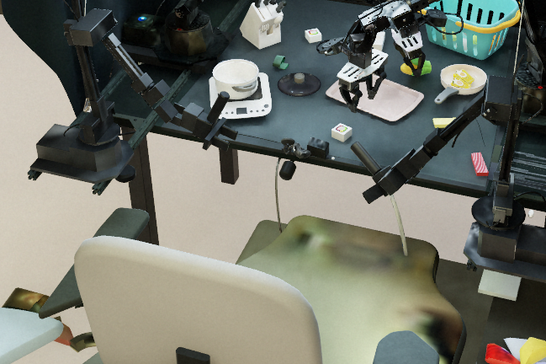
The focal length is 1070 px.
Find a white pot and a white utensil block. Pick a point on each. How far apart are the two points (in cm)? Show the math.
White pot: pixel (240, 76), depth ≈ 279.9 cm
White utensil block: pixel (249, 28), depth ≈ 299.6 cm
Difference across the image ≈ 13.2 cm
Depth difference = 299.6 − 279.9 = 19.7 cm
Straight-line distance = √(difference across the image² + depth difference²) = √(13.2² + 19.7²) = 23.7 cm
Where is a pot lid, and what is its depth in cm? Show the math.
Location: (297, 85)
Edges: (277, 84), (321, 84)
Span in pixels = 321 − 277 = 44 px
Real span ≈ 11.5 cm
Distance = focal length × real span ÷ span in pixels = 1070 × 11.5 ÷ 44 = 279.7 cm
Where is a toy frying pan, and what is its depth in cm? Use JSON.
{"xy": [482, 79], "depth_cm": 277.4}
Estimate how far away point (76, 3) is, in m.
2.610
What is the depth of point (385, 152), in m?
2.554
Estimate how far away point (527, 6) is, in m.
2.452
